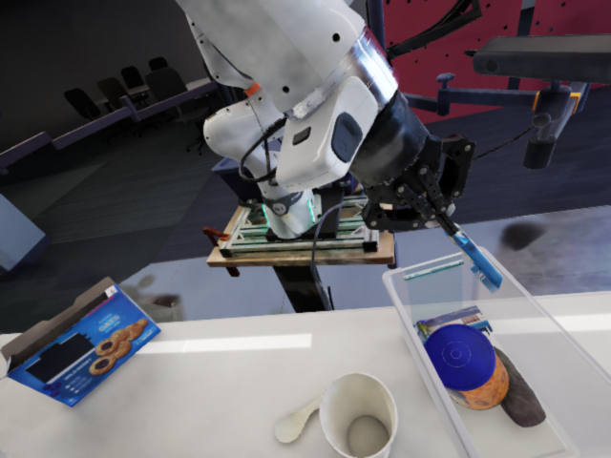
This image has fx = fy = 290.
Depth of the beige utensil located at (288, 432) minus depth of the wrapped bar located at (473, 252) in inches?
4
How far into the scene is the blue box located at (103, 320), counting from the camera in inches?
22
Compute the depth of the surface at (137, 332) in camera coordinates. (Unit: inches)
24
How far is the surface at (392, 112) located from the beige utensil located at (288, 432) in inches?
18
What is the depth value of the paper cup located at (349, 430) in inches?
16
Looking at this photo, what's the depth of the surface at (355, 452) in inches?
15
